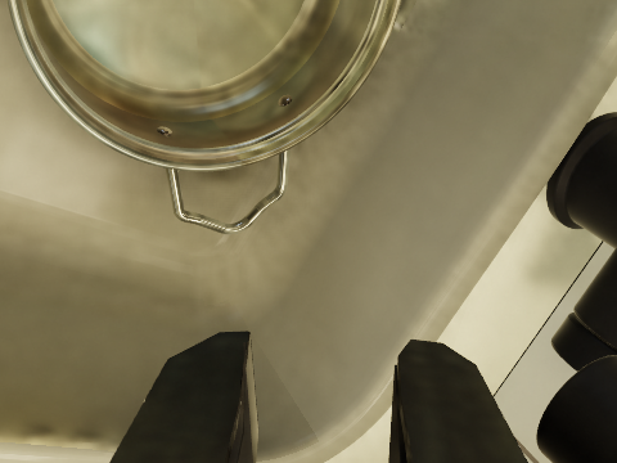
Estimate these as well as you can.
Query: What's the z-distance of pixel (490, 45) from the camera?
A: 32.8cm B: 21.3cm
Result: B
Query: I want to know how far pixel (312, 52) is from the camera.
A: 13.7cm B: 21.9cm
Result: B
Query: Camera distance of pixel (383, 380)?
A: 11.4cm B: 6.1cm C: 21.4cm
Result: C
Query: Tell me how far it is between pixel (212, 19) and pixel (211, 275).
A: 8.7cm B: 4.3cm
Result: A
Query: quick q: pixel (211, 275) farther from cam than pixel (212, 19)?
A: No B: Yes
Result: B
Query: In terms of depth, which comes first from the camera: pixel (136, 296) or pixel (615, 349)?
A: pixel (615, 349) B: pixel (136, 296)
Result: A
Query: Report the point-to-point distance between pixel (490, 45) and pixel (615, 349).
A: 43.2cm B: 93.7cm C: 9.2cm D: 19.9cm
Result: C
